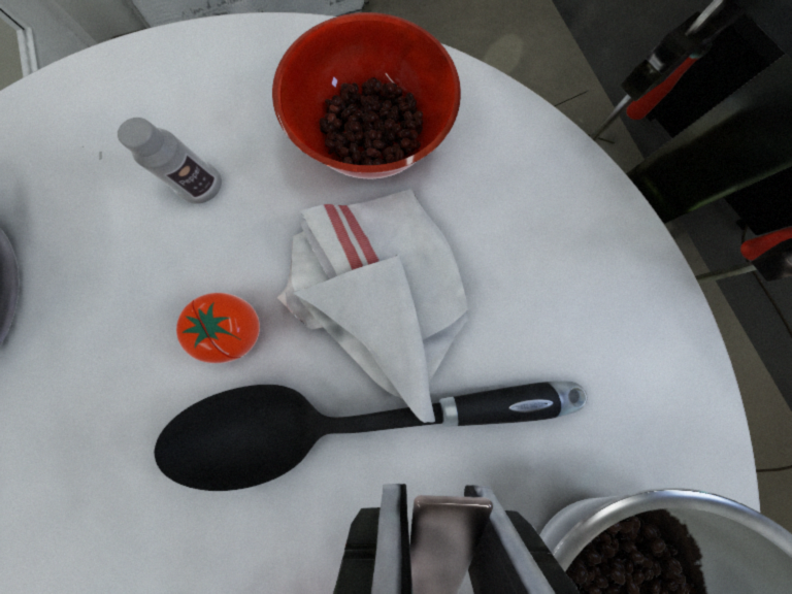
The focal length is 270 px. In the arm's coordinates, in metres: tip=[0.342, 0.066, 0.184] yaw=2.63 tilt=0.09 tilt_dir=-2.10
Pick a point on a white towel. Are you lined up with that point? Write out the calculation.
White towel: at (401, 284)
Spot straight below the gripper: (407, 398)
Gap right in the image: about -0.007 m
Gap up in the image: about 0.090 m
Image right, in the arm's axes = (cos(yaw), sin(yaw)) = (cos(2.63), sin(2.63)) = (-0.872, 0.490)
Image up, in the arm's axes = (-sin(yaw), cos(yaw)) = (-0.490, -0.872)
Move = gap right * image right + gap up * image up = -0.007 * (-0.872, 0.490) + 0.090 * (-0.490, -0.872) = (-0.038, -0.082) m
New position = tip + move = (0.342, 0.066) + (-0.038, -0.082) = (0.304, -0.016) m
Length of the move = sqrt((-0.038)^2 + (-0.082)^2) = 0.090 m
Lined up (within 0.02 m)? 0.090 >= 0.02, so no
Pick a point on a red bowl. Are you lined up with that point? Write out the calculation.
Red bowl: at (361, 33)
Spot straight below the gripper: (407, 398)
Gap right in the image: about -0.044 m
Gap up in the image: about 0.339 m
Image right, in the arm's axes = (cos(yaw), sin(yaw)) = (cos(2.63), sin(2.63)) = (-0.872, 0.490)
Image up, in the arm's axes = (-sin(yaw), cos(yaw)) = (-0.490, -0.872)
Move = gap right * image right + gap up * image up = -0.044 * (-0.872, 0.490) + 0.339 * (-0.490, -0.872) = (-0.128, -0.317) m
New position = tip + move = (0.342, 0.066) + (-0.128, -0.317) = (0.214, -0.251) m
Length of the move = sqrt((-0.128)^2 + (-0.317)^2) = 0.342 m
Lined up (within 0.02 m)? 0.342 >= 0.02, so no
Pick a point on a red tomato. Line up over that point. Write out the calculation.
Red tomato: at (209, 319)
Spot straight below the gripper: (407, 398)
Gap right in the image: about -0.157 m
Gap up in the image: about 0.067 m
Image right, in the arm's axes = (cos(yaw), sin(yaw)) = (cos(2.63), sin(2.63)) = (-0.872, 0.490)
Image up, in the arm's axes = (-sin(yaw), cos(yaw)) = (-0.490, -0.872)
Move = gap right * image right + gap up * image up = -0.157 * (-0.872, 0.490) + 0.067 * (-0.490, -0.872) = (0.104, -0.135) m
New position = tip + move = (0.342, 0.066) + (0.104, -0.135) = (0.446, -0.069) m
Length of the move = sqrt(0.104^2 + (-0.135)^2) = 0.170 m
Lined up before moving (within 0.02 m)? 0.170 >= 0.02, so no
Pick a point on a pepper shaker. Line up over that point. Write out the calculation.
Pepper shaker: at (140, 134)
Spot straight below the gripper: (407, 398)
Gap right in the image: about -0.206 m
Gap up in the image: about 0.205 m
Image right, in the arm's axes = (cos(yaw), sin(yaw)) = (cos(2.63), sin(2.63)) = (-0.872, 0.490)
Image up, in the arm's axes = (-sin(yaw), cos(yaw)) = (-0.490, -0.872)
Move = gap right * image right + gap up * image up = -0.206 * (-0.872, 0.490) + 0.205 * (-0.490, -0.872) = (0.079, -0.280) m
New position = tip + move = (0.342, 0.066) + (0.079, -0.280) = (0.421, -0.214) m
Length of the move = sqrt(0.079^2 + (-0.280)^2) = 0.291 m
Lined up before moving (within 0.02 m)? 0.291 >= 0.02, so no
